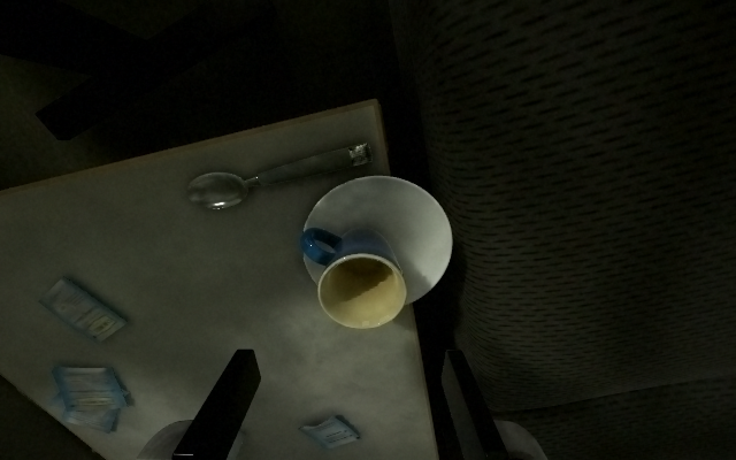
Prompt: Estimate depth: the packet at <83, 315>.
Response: Roughly 25.2 cm.

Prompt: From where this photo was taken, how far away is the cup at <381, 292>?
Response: Close to 18.6 cm.

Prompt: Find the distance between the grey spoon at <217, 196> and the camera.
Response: About 20.2 cm.

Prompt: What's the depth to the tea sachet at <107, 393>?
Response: It's 30.2 cm away.

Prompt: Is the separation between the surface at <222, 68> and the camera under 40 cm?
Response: no

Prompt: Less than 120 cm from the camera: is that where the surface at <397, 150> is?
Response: yes

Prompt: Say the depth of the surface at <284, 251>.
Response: 22.6 cm from the camera.

